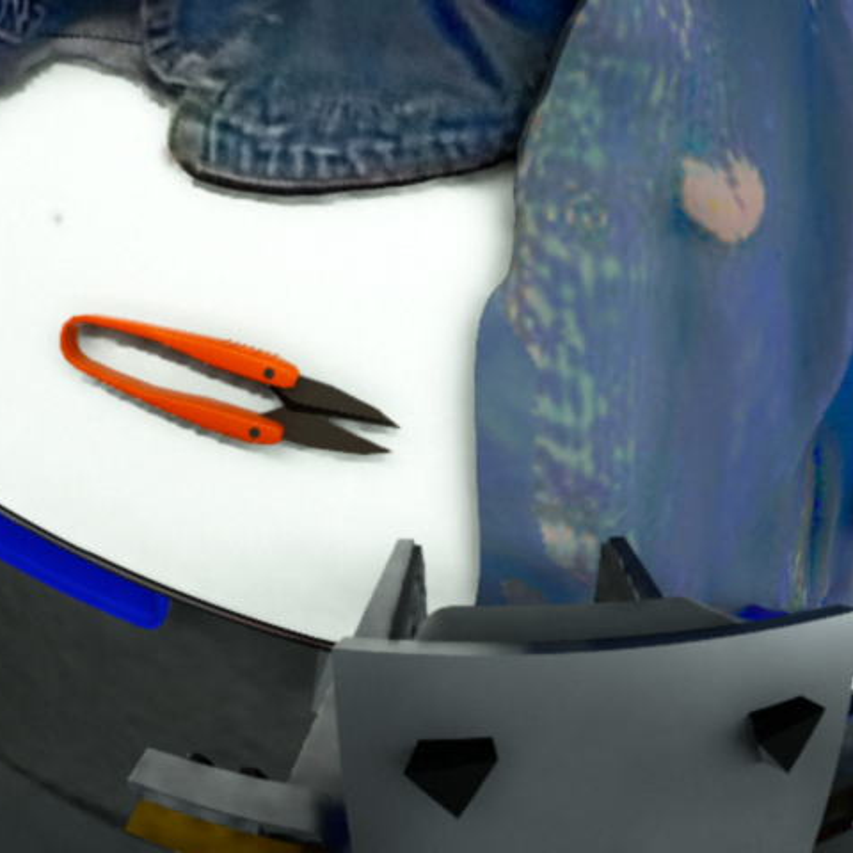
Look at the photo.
Input: Work out how much the end effector should move sideways and vertically to point at the orange handled thread snips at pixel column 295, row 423. Spell it out.
Output: left: fifty-eight millimetres, up: thirty-eight millimetres
Input: You're trying to reach the spot at pixel column 679, row 294. Move left or right?
Output: right
Input: Under 100 millimetres from my fingertips to the spot at pixel column 516, row 6? Write 1 for yes and 0 for no.
Output: 0
Input: What's the spacing between the jaw tips and the spot at pixel column 230, row 192? Spell it out.
Output: one hundred twenty-nine millimetres
